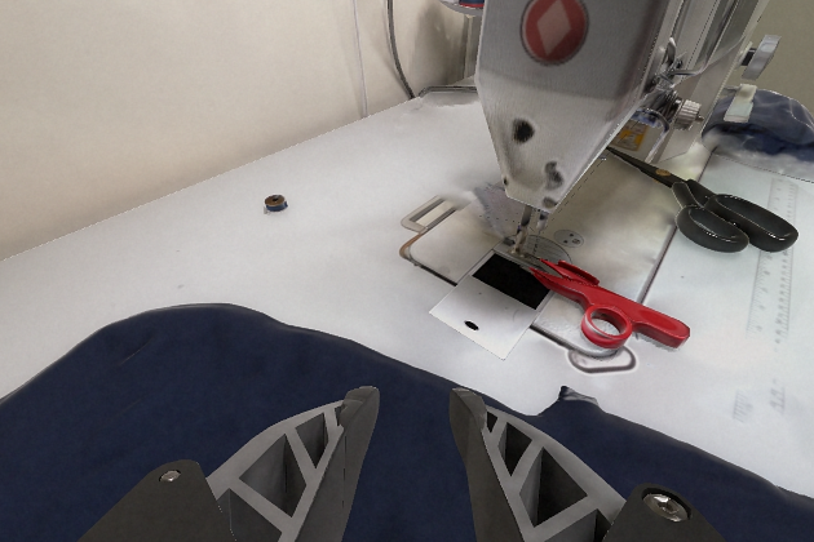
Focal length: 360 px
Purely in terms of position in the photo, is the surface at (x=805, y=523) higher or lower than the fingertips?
Lower.

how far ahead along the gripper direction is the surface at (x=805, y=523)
0.04 metres.

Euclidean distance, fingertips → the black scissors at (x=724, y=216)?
0.39 metres.

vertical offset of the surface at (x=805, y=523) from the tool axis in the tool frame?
Down 0.07 metres.

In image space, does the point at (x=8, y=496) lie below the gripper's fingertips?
Yes.

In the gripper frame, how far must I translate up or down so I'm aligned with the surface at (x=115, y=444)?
Down 0.05 metres.

